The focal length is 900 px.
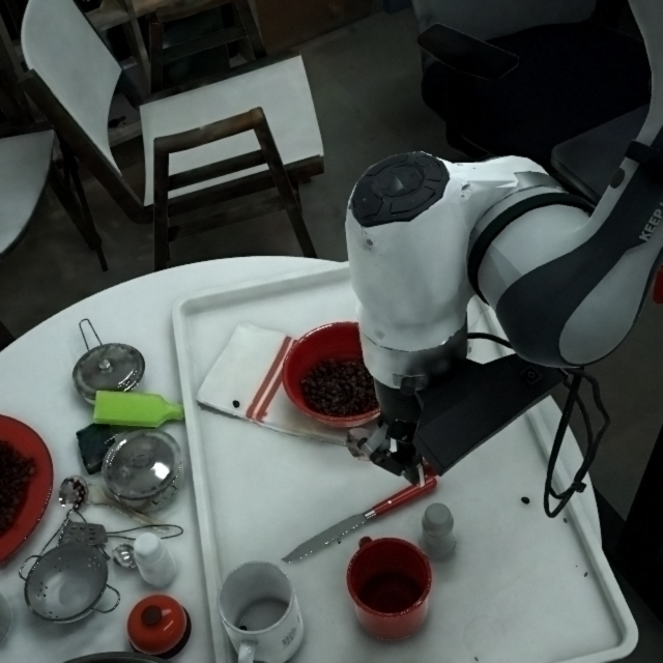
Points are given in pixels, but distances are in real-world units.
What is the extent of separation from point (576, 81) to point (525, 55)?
0.510 ft

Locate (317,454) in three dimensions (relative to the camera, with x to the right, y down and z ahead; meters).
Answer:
(-0.018, 0.158, 1.162)

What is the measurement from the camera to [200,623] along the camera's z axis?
103.5 centimetres

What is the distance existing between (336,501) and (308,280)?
1.206 ft

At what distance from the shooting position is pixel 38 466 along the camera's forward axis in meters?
1.170

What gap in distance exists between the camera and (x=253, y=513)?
111.5 centimetres

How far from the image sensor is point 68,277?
8.083 feet

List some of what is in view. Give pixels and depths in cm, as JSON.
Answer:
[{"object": "knife", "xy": [403, 498], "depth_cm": 109.9}, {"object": "guest chair", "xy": [232, 145], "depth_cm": 218.2}, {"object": "red dome", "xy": [172, 630], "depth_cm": 99.6}, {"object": "large red plate", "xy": [33, 513], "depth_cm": 112.3}, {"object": "small metal bowl", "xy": [84, 582], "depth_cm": 107.1}, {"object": "red mug", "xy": [381, 577], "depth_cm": 104.3}]

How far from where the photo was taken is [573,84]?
2095 mm

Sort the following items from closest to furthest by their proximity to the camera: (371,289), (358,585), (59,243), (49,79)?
1. (371,289)
2. (358,585)
3. (49,79)
4. (59,243)

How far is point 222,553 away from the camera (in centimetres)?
108.2

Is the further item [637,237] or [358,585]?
[358,585]

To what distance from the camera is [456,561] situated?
3.446 ft

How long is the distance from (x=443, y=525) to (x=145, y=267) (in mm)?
1631

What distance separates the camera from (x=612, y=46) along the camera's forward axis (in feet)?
7.160

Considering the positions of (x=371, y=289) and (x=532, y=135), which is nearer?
(x=371, y=289)

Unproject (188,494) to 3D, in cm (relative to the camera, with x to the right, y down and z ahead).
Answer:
(-18.2, 20.7, 114.6)

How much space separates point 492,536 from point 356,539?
6.32 inches
